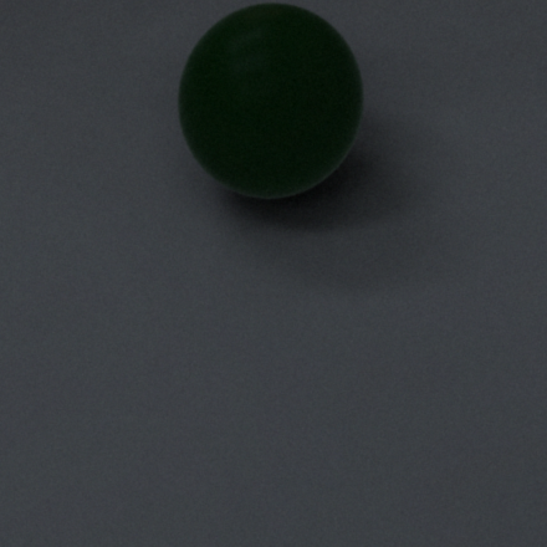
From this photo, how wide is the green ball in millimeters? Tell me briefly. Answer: 42 mm wide.
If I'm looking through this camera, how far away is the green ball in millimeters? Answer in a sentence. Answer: I'd say 454 mm.
